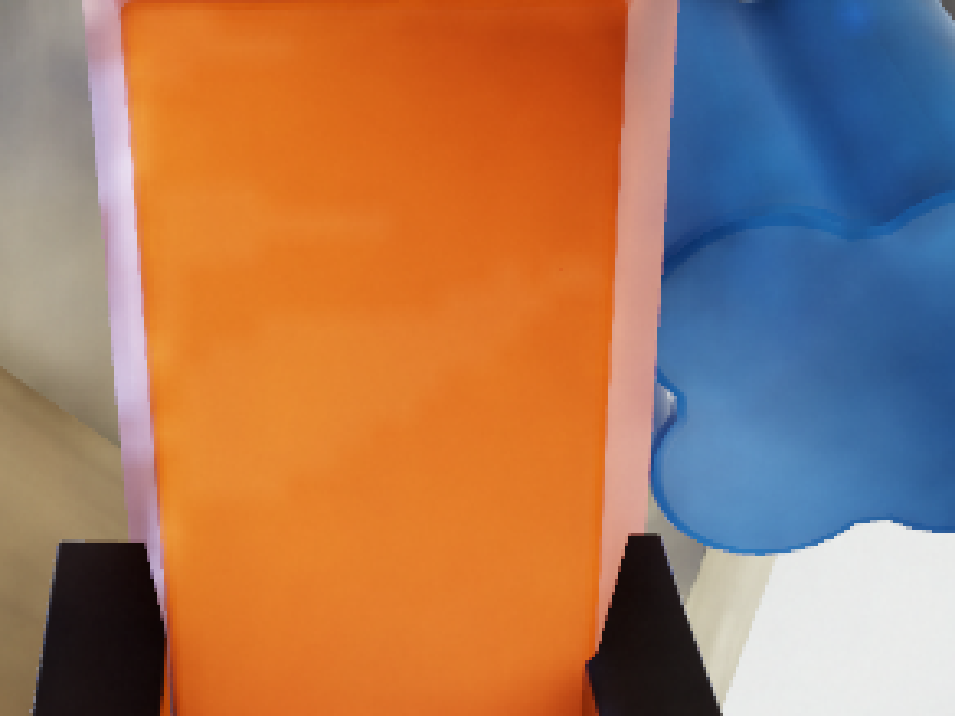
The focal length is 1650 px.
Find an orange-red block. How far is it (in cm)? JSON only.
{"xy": [325, 171], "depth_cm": 9.0}
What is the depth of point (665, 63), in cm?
10.4
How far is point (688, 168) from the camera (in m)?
0.135
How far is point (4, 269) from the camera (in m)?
0.179
